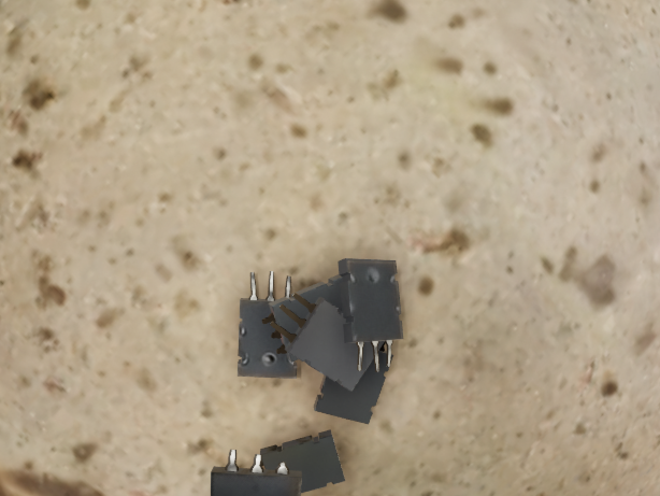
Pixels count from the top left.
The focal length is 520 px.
(1) Between the spot at pixel column 225, row 486 and the spot at pixel column 263, row 332, which is further from where the shot was taken?
Solution: The spot at pixel column 263, row 332 is the farther one.
(2) Between the spot at pixel column 263, row 473 and the spot at pixel column 304, row 443, which is further from where the shot was taken?
Solution: The spot at pixel column 304, row 443 is the farther one.
(3) distance from the spot at pixel column 263, row 473 to the black transistor at column 371, row 324? (Unit: centimetres)
Solution: Estimated: 6.5 centimetres.
(4) Depth estimate for the black transistor at column 371, row 324, please. (Unit: centimetres)
Solution: About 15.7 centimetres from the camera.
(5) Tell me if the spot at pixel column 321, row 401 is nearer to the camera than 28 centimetres. Yes or no?
Solution: yes
(6) Give me the range from the camera to the spot at pixel column 370, row 295. (Unit: centimetres)
Solution: It's roughly 15.9 centimetres from the lens.
